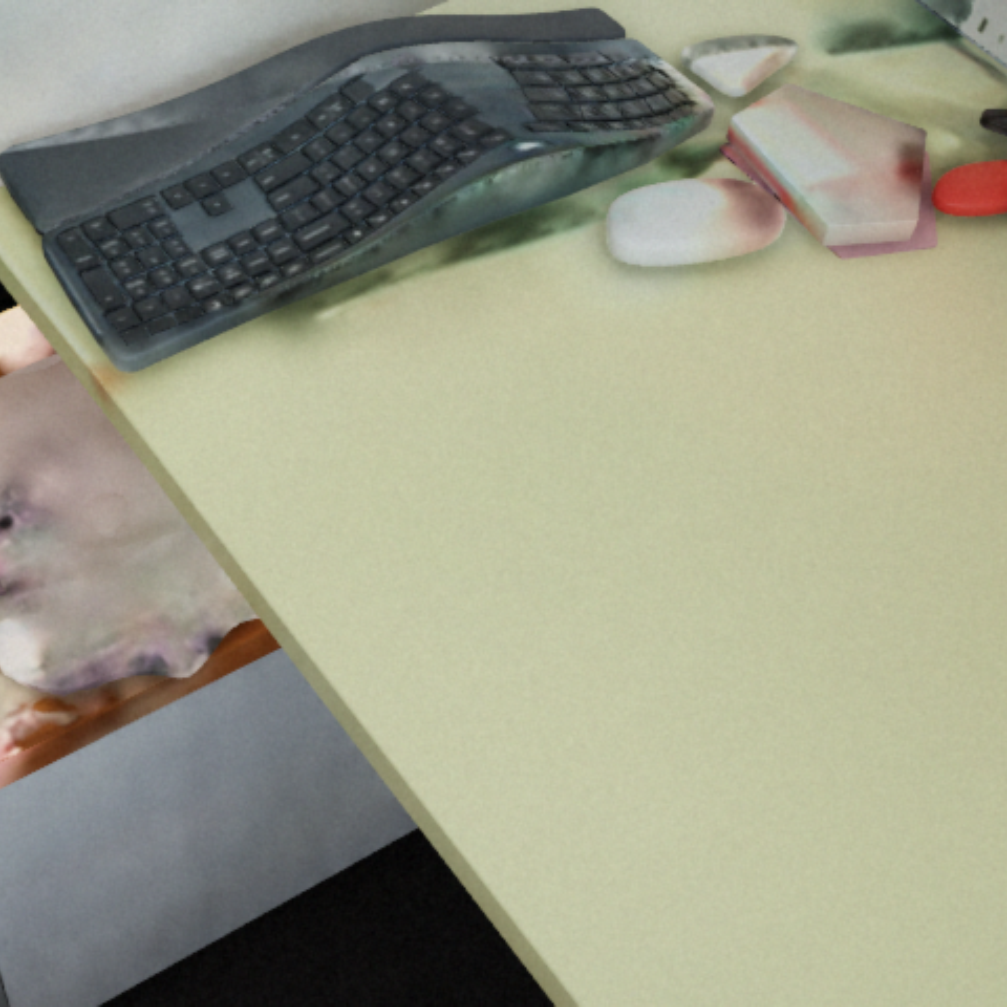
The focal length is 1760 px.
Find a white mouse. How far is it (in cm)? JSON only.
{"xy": [672, 238], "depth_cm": 107.4}
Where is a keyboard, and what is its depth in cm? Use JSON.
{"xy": [185, 250], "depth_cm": 107.2}
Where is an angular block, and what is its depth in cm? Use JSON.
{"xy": [827, 187], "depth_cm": 111.0}
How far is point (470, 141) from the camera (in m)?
1.095
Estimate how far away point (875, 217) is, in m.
1.095
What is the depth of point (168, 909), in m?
1.617
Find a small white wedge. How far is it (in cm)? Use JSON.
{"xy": [731, 68], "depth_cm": 118.4}
